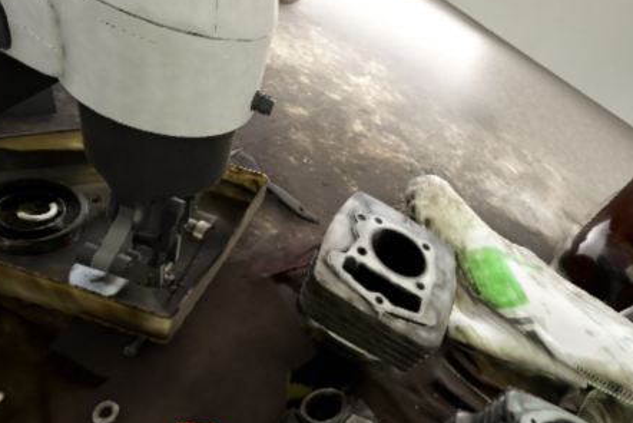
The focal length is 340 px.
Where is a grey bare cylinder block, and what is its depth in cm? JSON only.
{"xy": [367, 283], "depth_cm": 30.6}
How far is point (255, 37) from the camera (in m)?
0.14
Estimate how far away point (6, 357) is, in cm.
23.5
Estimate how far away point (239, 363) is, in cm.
29.4
